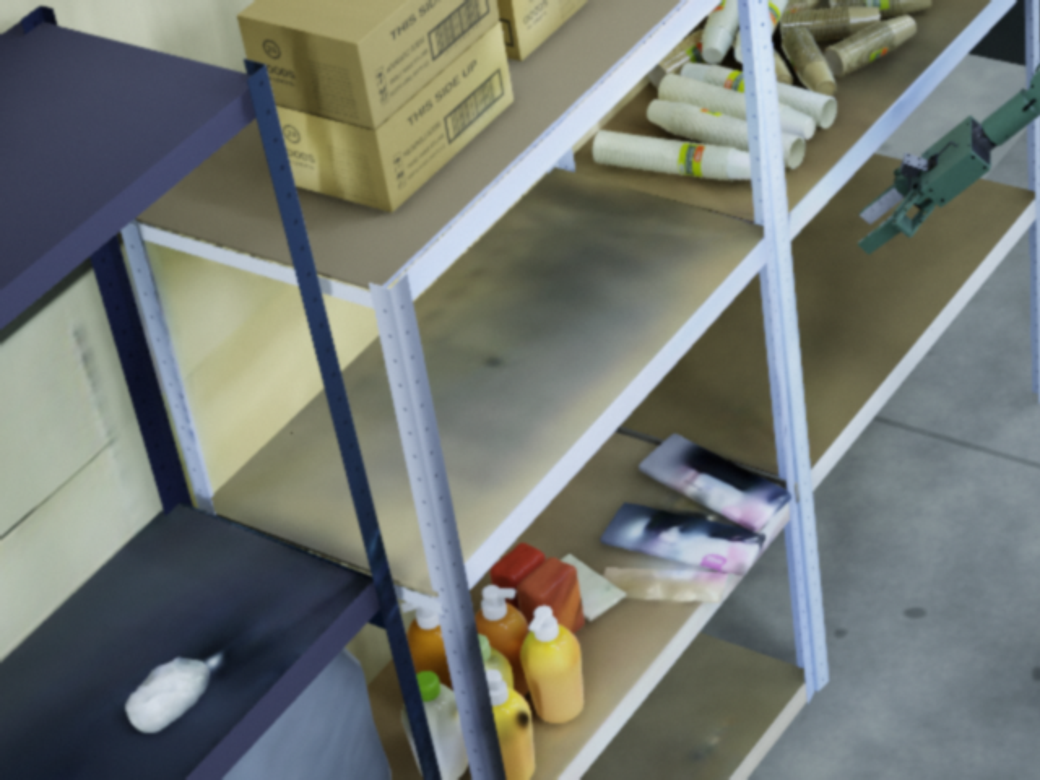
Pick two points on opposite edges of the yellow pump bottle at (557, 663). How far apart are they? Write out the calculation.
True span ≈ 8.7 cm
Edges: (523, 666), (581, 662)
Span in the image = sqrt((581 - 523)^2 + (666 - 662)^2) = 58 px
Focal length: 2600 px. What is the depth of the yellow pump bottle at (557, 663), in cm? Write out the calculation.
Depth = focal length * true span / span in the image = 2600 * 8.7 / 58 = 390.0 cm
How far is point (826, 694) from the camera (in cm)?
453.5
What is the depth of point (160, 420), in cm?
340.9
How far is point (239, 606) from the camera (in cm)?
333.2
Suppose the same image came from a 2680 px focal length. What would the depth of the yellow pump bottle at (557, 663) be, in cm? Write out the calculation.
Depth = focal length * true span / span in the image = 2680 * 8.7 / 58 = 402.0 cm
